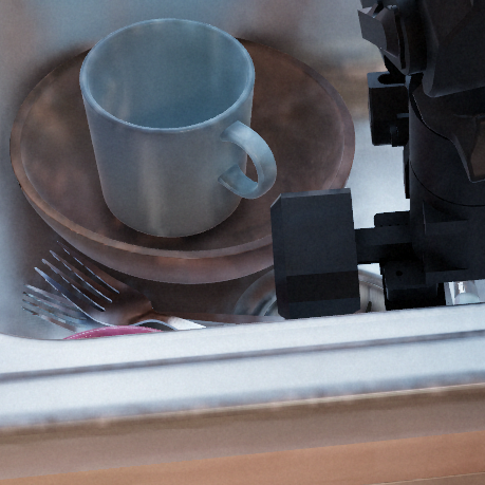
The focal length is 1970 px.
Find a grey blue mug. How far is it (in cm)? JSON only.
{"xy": [199, 74], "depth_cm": 108.5}
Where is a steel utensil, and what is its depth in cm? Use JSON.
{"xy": [87, 322], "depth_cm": 103.3}
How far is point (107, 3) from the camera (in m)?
1.113
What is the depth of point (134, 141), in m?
1.013
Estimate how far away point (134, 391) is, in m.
0.732
